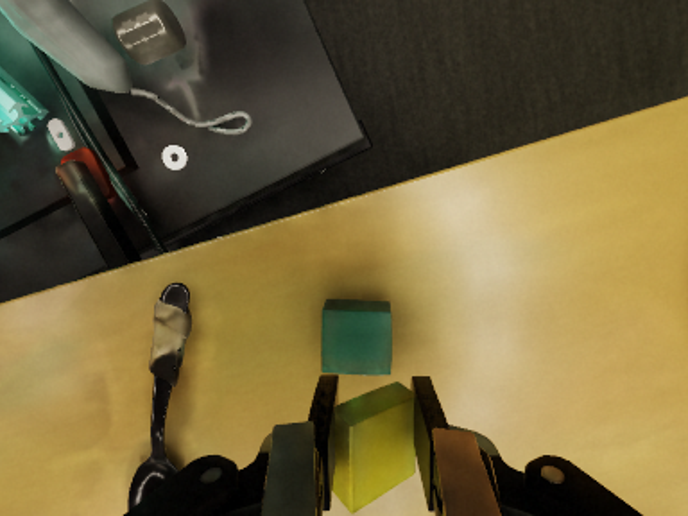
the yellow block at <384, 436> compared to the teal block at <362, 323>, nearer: the yellow block
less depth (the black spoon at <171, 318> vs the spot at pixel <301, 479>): the spot at pixel <301, 479>
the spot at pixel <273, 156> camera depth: 28 cm
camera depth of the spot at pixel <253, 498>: 8 cm
